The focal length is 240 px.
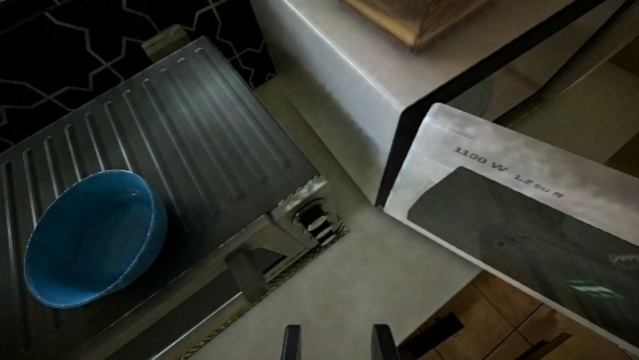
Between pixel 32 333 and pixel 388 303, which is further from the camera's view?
pixel 388 303

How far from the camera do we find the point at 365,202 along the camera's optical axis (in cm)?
48.7

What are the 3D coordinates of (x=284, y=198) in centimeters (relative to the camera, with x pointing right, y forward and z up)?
(-3.5, 23.7, -1.8)

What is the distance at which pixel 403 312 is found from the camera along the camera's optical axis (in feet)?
1.327

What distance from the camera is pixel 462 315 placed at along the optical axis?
1.159 metres

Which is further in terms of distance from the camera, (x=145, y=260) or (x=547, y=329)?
(x=547, y=329)

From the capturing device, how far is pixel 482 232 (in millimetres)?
274

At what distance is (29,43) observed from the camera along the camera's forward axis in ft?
1.152

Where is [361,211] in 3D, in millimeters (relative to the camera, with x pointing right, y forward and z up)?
(86, 481, -64)

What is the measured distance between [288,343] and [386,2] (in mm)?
241

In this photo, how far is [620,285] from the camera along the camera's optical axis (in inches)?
8.36

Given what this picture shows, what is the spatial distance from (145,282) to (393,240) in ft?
1.251

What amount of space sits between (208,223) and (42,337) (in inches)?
6.79

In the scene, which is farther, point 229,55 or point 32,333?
point 229,55

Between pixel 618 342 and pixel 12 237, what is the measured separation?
766 mm

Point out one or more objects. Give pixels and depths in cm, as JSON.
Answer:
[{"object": "blue bowl", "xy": [83, 238], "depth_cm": 23.8}]

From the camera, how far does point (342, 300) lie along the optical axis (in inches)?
16.66

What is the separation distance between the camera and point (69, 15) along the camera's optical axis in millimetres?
354
